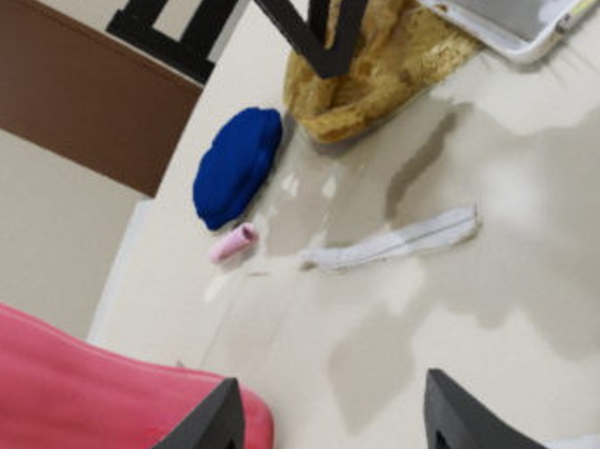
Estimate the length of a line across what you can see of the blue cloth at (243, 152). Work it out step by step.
Real span ≈ 12.3 cm
Endpoints: (202, 220), (271, 108)
Apparent span = √((271 − 202)² + (220 − 108)²) = 132 px
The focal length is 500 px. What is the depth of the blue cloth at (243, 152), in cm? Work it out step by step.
Depth = focal length × real span ÷ apparent span = 500 × 12.3 ÷ 132 = 46.6 cm
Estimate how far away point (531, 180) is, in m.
0.213
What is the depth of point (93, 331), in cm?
157.8
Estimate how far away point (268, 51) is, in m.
0.539
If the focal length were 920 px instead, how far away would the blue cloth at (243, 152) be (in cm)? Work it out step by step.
Depth = focal length × real span ÷ apparent span = 920 × 12.3 ÷ 132 = 85.7 cm
